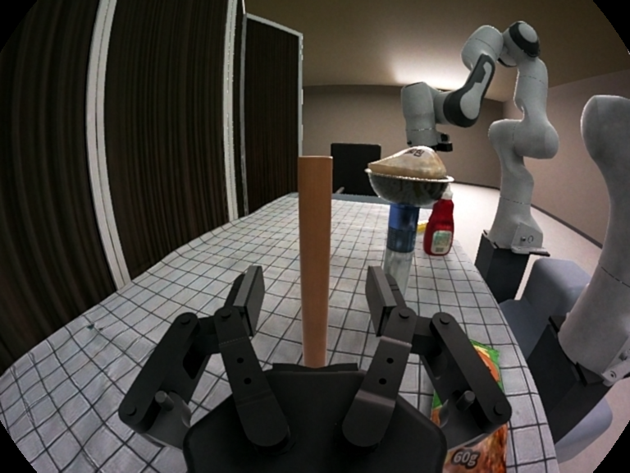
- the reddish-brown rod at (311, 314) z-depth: 21.9 centimetres
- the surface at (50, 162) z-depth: 24.1 centimetres
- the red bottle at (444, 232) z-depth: 53.4 centimetres
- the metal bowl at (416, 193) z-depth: 29.8 centimetres
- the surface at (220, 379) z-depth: 24.9 centimetres
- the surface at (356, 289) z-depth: 43.8 centimetres
